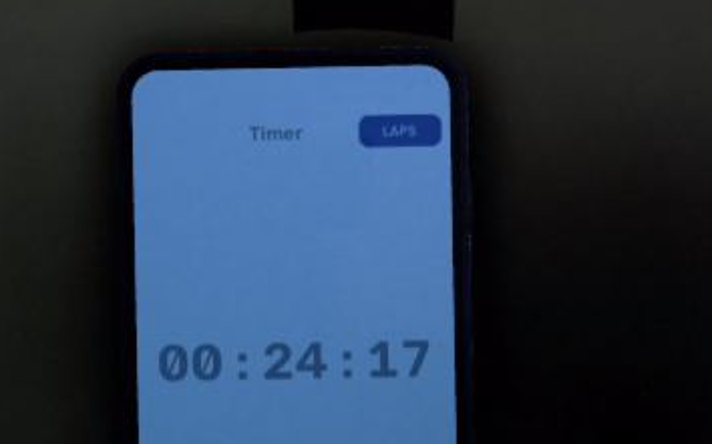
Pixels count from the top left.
Going straight from pixel (342, 161) to the smartphone near (252, 207) covers 1 in.
The camera sees the smartphone near (252, 207) at a depth of 6 in.
Pixel (107, 228) lies at roughly 6 in from the camera.
Along the camera's viewing axis, pixel (111, 418) is 6 in out.
Pixel (310, 296) sits 6 in from the camera.
The depth of pixel (642, 167) is 6 in.
Pixel (588, 27) appears at a camera distance of 6 in.
Straight-line distance, pixel (310, 296) to pixel (642, 167): 3 in.
